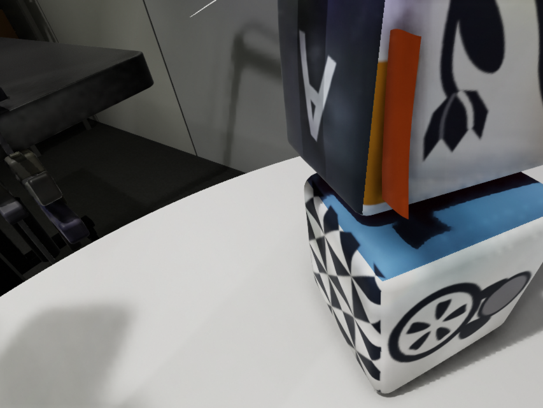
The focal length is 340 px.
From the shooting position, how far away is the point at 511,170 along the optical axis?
4.81 inches

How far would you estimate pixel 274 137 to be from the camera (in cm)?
135.1

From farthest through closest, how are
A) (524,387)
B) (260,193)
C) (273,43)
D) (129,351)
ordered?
1. (273,43)
2. (260,193)
3. (129,351)
4. (524,387)

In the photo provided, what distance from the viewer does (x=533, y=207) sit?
0.120 m

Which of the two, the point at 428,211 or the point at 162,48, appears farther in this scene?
the point at 162,48

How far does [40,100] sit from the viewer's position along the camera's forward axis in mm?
319

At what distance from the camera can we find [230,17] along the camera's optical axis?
45.04 inches

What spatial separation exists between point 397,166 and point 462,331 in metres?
0.089

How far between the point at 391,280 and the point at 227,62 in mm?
1311

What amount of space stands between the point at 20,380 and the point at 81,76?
29.4cm

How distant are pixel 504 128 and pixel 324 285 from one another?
0.337 ft

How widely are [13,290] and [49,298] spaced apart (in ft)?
0.123

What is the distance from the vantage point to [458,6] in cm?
8.5

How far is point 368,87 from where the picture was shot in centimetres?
9.3

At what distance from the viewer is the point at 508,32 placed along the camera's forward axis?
94 mm

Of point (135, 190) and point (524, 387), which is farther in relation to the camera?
point (135, 190)

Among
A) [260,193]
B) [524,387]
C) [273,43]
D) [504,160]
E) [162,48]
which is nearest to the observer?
[504,160]

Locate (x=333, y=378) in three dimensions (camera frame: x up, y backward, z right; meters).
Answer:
(-0.083, -0.163, 0.029)

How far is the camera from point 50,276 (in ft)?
0.810

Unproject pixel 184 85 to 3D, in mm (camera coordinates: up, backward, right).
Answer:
(544, -1539, -398)

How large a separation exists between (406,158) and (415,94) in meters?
0.018

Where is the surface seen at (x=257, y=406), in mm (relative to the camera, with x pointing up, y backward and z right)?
(-94, -158, -7)

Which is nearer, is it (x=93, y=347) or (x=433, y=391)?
(x=433, y=391)
